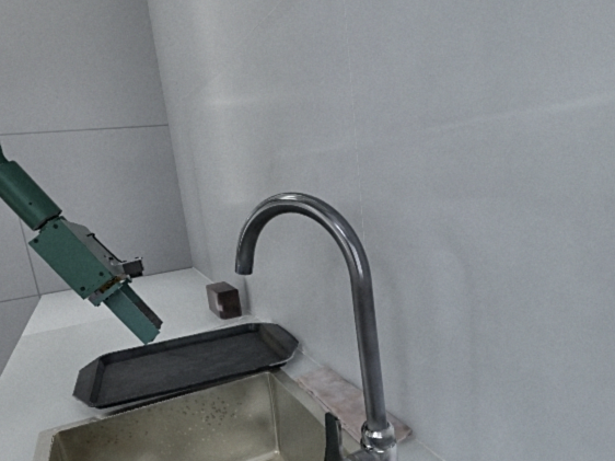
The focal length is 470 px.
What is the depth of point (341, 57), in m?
0.63
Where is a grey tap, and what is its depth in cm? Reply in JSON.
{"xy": [381, 447], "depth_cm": 51.7}
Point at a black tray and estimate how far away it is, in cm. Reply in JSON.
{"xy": [232, 343], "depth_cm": 108.8}
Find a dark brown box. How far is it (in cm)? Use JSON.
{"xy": [223, 307], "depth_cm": 126.2}
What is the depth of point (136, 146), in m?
1.89
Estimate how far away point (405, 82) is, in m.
0.52
